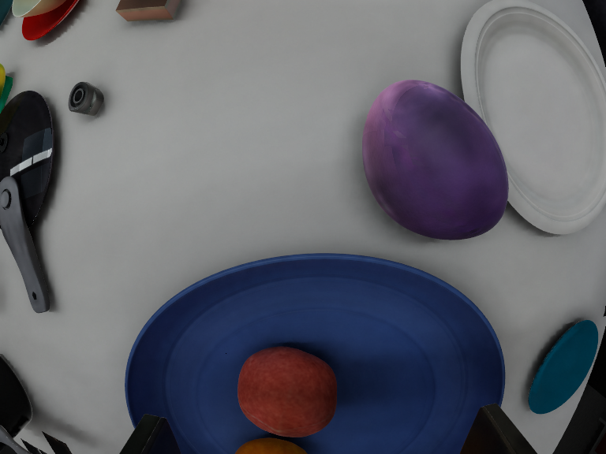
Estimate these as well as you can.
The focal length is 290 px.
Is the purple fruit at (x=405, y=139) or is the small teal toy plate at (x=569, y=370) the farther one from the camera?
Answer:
the small teal toy plate
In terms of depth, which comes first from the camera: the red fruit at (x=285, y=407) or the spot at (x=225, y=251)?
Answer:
the red fruit at (x=285, y=407)
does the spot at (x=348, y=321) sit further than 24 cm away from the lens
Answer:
no
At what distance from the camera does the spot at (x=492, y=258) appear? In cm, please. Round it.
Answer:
16 cm
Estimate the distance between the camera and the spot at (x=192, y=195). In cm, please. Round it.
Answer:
16 cm
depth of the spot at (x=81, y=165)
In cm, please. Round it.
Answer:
16 cm
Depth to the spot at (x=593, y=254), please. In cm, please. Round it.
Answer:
16 cm
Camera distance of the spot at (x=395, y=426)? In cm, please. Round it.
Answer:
17 cm
